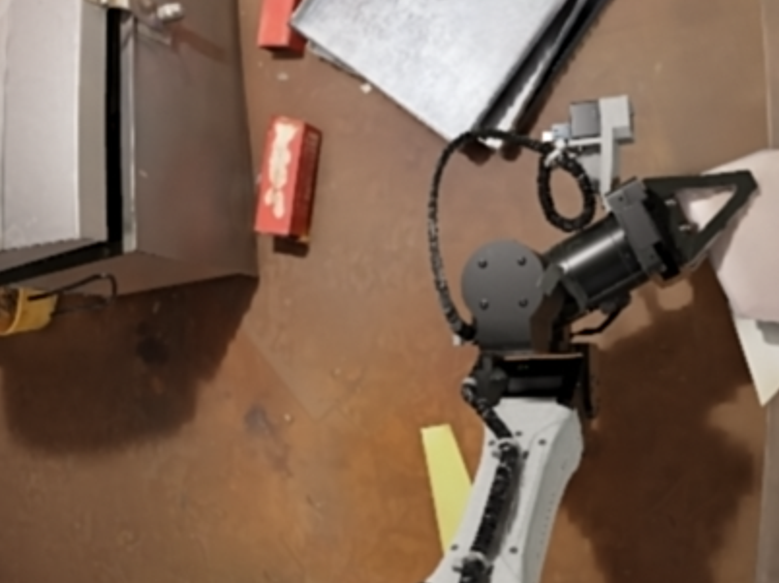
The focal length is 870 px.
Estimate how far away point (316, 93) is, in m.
0.880
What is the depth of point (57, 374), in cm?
100.0
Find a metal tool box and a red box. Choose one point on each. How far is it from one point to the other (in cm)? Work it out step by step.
Metal tool box: at (165, 153), depth ≈ 76.9 cm
Red box: at (297, 161), depth ≈ 83.5 cm
Difference in the image plane ≈ 11.4 cm
Depth difference = 83.5 − 76.9 = 6.6 cm
Distance = √(difference in the image plane² + depth difference²) = √(11.4² + 6.6²) = 13.2 cm
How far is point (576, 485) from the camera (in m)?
0.738
